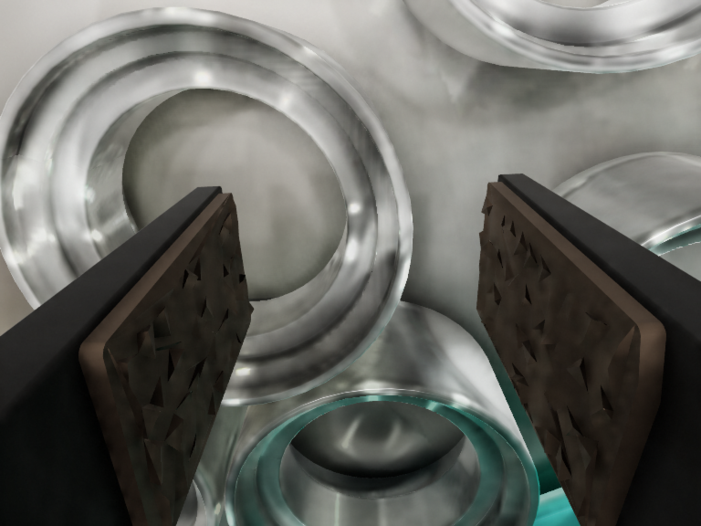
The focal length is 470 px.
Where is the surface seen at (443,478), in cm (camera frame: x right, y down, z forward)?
(2.7, 6.3, 13.8)

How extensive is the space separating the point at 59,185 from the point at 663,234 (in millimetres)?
109

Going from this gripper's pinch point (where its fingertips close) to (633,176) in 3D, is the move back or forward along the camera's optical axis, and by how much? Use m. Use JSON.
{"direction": "forward", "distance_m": 0.019}

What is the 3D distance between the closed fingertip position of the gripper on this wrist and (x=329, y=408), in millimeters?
45

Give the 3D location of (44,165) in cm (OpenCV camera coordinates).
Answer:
(-5.4, -1.7, 8.3)

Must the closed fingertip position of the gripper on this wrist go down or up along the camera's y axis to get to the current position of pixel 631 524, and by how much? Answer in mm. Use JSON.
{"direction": "down", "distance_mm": 25}

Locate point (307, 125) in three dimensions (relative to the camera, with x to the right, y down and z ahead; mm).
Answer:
(-8, -24, 84)

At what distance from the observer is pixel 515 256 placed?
2.50 inches

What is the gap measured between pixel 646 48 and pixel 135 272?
8.2 cm

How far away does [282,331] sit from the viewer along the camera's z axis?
0.331ft

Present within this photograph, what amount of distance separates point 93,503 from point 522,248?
0.053 meters

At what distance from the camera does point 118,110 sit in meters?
0.083

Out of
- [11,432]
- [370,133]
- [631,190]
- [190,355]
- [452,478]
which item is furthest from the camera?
[452,478]

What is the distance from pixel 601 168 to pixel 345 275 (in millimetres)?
67

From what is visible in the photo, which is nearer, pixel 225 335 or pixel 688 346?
pixel 688 346

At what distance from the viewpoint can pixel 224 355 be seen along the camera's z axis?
69 millimetres

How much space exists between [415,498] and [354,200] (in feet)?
0.322

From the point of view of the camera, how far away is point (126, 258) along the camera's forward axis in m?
0.051

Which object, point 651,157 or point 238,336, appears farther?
point 651,157

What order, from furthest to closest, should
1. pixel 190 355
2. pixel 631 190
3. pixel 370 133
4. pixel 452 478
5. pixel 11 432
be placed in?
1. pixel 452 478
2. pixel 631 190
3. pixel 370 133
4. pixel 190 355
5. pixel 11 432

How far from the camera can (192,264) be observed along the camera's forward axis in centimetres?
5.7

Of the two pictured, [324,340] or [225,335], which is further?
[324,340]

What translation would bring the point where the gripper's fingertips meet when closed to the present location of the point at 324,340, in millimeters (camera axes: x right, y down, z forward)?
(-7, 17, 15)

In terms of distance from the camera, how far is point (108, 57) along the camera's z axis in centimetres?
7.5

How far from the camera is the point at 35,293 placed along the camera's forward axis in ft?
0.288

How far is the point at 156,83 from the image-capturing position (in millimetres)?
81

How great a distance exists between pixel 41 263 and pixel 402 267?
0.068 meters
